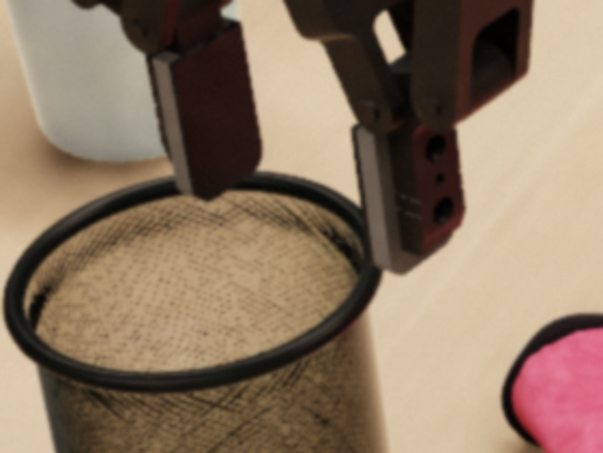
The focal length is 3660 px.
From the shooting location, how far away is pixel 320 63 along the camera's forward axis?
1.128 meters

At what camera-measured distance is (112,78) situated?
107.2 cm

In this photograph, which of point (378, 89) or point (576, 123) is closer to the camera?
point (378, 89)

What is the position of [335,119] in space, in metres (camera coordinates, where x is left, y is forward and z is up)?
(-0.010, 1.098, 0.032)

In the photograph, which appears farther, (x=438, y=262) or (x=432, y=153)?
(x=438, y=262)

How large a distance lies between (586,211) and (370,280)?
0.206 m

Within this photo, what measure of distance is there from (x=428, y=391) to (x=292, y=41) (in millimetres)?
201

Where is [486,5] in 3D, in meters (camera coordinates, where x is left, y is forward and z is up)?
(-0.037, 0.736, 0.044)

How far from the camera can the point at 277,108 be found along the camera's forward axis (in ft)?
3.636

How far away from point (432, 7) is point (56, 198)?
0.362 meters

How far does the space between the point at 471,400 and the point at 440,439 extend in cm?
1.8

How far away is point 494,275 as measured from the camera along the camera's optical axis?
1015mm

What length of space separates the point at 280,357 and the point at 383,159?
0.221ft

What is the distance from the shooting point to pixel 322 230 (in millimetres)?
880

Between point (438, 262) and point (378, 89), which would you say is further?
point (438, 262)

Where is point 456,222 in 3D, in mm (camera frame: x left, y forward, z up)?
(-33, 790, 1)

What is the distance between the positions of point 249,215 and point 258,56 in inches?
9.84

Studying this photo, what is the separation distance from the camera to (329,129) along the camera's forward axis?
1094 millimetres

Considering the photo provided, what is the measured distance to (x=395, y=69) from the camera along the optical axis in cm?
76.4

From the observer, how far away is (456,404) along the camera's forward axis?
0.965 metres

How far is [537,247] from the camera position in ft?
3.359
